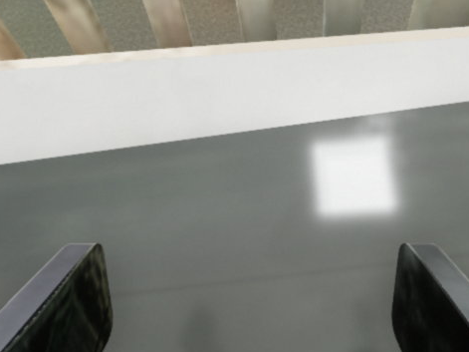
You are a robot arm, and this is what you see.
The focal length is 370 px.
Input: Test item: indicate whether point 341,227 is located left or right of the gripper.
Output: right
Input: Test item: indicate whether point 54,173 is located left or right of the gripper.
Output: left
Input: Moving forward 0.03 m along where it's aimed, does the hand stay short of point 54,173?
Output: yes
